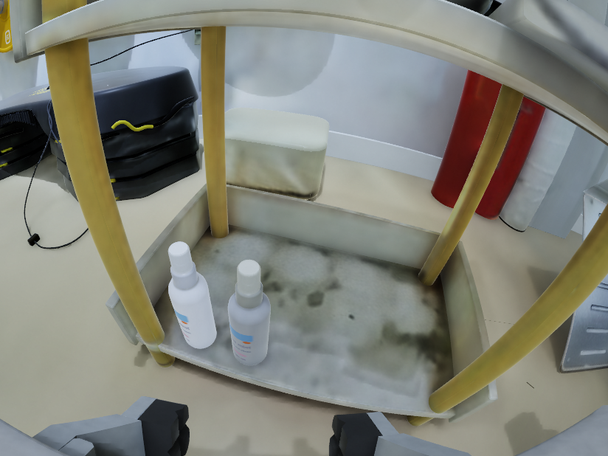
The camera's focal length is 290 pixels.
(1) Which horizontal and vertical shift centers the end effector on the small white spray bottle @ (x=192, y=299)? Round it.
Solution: 0.06 m left, 0.03 m up
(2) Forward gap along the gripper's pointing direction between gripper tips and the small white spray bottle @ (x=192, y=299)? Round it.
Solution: Roughly 0.16 m
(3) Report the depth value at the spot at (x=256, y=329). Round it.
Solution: Roughly 0.23 m
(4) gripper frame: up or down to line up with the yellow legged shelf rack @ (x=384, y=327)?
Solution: Down
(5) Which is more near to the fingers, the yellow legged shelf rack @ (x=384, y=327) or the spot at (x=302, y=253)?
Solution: The yellow legged shelf rack @ (x=384, y=327)
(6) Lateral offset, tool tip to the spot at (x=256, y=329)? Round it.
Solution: 0.01 m left
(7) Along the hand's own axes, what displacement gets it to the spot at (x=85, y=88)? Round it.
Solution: 0.10 m left, 0.15 m up, 0.03 m forward
